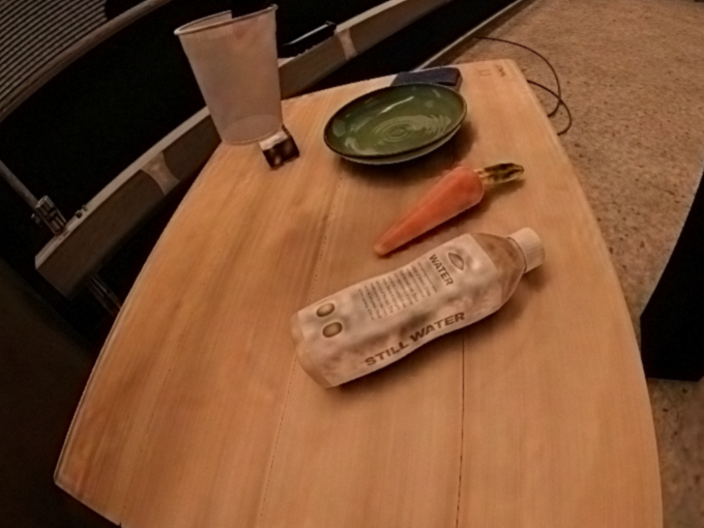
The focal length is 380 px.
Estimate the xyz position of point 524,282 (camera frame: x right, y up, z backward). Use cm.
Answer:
(15.1, -1.6, -30.8)

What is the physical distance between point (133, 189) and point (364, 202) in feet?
2.29

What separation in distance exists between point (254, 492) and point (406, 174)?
14.98 inches

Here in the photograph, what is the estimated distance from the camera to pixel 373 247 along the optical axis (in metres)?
0.39

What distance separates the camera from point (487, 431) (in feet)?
0.79

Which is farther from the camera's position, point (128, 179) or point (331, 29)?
point (331, 29)

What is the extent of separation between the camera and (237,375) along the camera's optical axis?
0.34m

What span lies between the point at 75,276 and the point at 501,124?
0.99 m

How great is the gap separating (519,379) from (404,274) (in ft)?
0.39

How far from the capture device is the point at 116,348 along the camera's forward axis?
1.350 feet

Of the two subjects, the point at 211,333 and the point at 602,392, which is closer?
the point at 602,392

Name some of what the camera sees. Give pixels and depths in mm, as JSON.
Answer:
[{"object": "orange carrot", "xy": [422, 214], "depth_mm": 363}, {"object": "translucent plastic cup", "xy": [251, 85], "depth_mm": 296}, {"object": "white bottle", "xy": [436, 309], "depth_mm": 265}]

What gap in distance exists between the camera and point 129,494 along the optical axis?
0.28 metres

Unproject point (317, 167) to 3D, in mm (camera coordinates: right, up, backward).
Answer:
(-49, 138, -526)

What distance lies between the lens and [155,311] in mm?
433

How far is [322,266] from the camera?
0.39 meters

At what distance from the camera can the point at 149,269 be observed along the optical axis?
497mm
